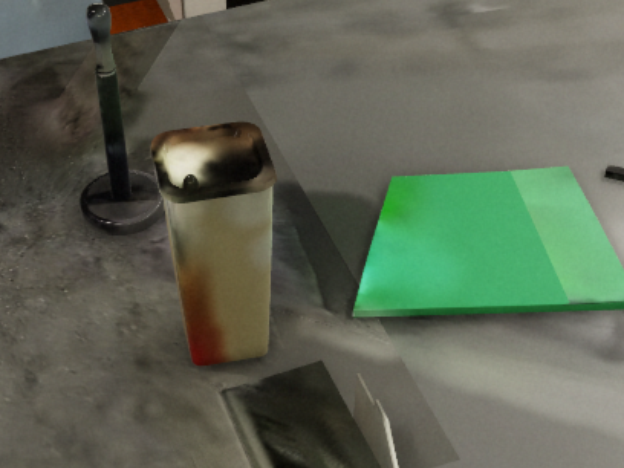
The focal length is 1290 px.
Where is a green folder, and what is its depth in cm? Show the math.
Location: (496, 230)
Edge pixels: (370, 244), (606, 237)
Apparent size = sqrt((606 - 370)^2 + (244 - 237)^2) = 236 px
Real size: about 30.6 cm
Distance = focal length * real size / apparent size = 1290 * 30.6 / 236 = 167.3 cm
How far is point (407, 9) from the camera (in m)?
2.17
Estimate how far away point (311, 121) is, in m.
1.94
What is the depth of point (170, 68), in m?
2.08
